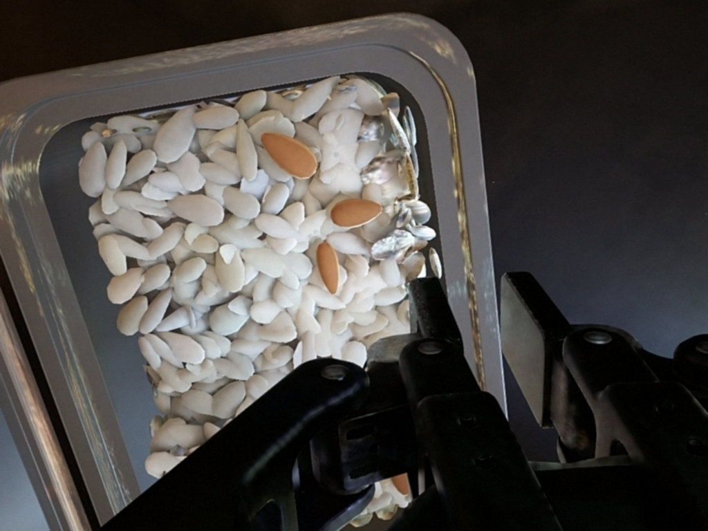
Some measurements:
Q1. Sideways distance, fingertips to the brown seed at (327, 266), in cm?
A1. I need to move sideways to line up with the brown seed at (327, 266), and the move is 3.7 centimetres to the left.

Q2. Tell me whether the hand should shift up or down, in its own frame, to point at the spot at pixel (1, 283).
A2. For pointing at the spot at pixel (1, 283), the required vertical shift in the tool frame is down.

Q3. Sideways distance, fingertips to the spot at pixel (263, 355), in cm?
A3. I need to move sideways to line up with the spot at pixel (263, 355), and the move is 5.9 centimetres to the left.

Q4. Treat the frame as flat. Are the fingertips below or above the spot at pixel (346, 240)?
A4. The fingertips appear below the spot at pixel (346, 240) in the frame.

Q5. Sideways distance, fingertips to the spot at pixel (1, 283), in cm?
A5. I need to move sideways to line up with the spot at pixel (1, 283), and the move is 16.4 centimetres to the left.

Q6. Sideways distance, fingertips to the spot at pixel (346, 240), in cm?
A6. I need to move sideways to line up with the spot at pixel (346, 240), and the move is 3.1 centimetres to the left.

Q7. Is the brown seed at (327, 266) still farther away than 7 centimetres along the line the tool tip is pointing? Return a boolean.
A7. false

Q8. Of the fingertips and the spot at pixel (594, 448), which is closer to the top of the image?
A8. The fingertips are closer to the top edge than the spot at pixel (594, 448).

